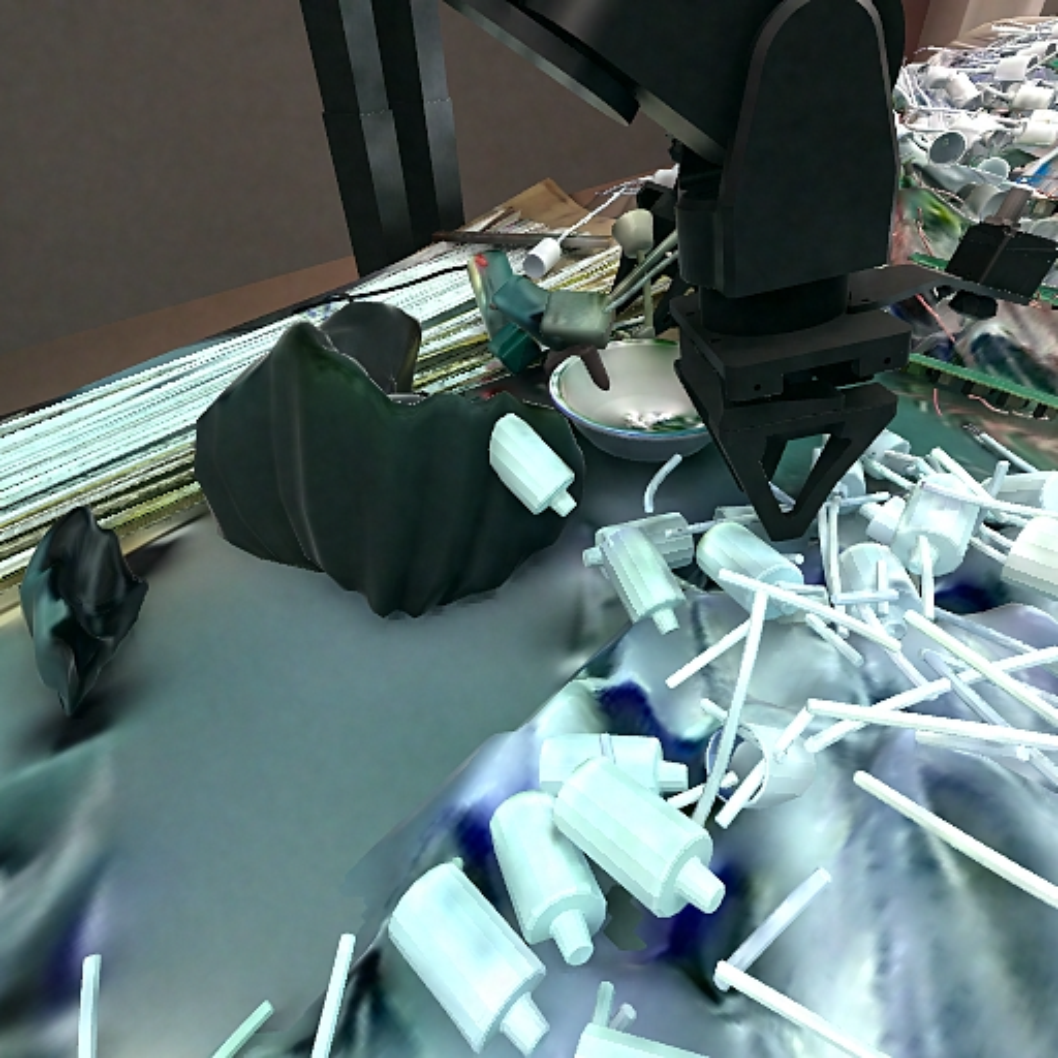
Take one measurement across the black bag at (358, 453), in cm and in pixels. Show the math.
True span ≈ 17.4 cm
Edges: (240, 376), (522, 561)
Span in the image = sqrt((522 - 240)^2 + (561 - 376)^2) = 337 px
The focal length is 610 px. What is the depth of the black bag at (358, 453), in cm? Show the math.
Distance from the camera = focal length * true span / span in the image = 610 * 17.4 / 337 = 31.5 cm
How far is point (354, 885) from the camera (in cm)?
21.1
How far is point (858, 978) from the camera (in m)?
0.165
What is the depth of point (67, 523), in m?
0.319
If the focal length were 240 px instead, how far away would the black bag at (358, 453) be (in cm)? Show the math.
Distance from the camera = focal length * true span / span in the image = 240 * 17.4 / 337 = 12.4 cm
